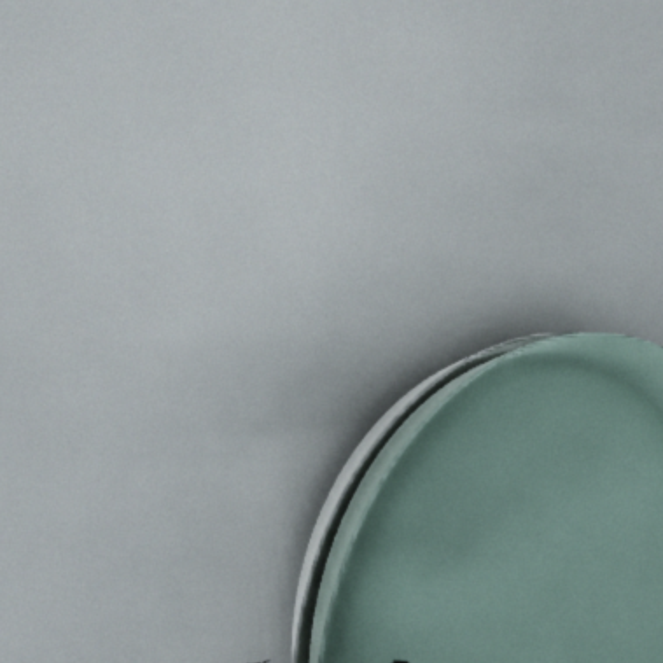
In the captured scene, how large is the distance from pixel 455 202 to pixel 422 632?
135 millimetres

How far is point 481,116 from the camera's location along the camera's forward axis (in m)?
0.194

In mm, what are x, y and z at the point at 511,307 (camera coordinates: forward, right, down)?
(200, 64, -10)

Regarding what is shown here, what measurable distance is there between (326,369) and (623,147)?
153 millimetres

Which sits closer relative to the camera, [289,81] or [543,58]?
[289,81]

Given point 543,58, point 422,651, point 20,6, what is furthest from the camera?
point 543,58

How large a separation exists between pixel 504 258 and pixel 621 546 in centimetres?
10.6

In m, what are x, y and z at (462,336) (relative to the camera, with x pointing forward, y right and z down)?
(0.192, 0.045, 0.001)

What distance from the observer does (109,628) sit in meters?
0.152

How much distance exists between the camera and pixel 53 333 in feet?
0.473

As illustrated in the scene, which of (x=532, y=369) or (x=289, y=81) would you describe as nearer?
(x=289, y=81)

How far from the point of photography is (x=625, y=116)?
8.62 inches

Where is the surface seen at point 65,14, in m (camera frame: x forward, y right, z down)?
(0.142, -0.075, -0.090)

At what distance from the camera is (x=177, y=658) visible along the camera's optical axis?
15.9 cm

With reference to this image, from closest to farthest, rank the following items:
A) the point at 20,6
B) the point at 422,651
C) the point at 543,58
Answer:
1. the point at 20,6
2. the point at 422,651
3. the point at 543,58

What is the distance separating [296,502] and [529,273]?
11.5 cm

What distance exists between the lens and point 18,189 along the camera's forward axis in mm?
140

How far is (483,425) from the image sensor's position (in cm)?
17.9

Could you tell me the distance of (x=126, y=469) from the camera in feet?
0.501

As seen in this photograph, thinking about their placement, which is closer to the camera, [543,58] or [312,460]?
[312,460]

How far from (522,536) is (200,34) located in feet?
0.613

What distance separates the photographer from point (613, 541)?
200mm

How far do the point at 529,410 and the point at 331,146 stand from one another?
108 millimetres
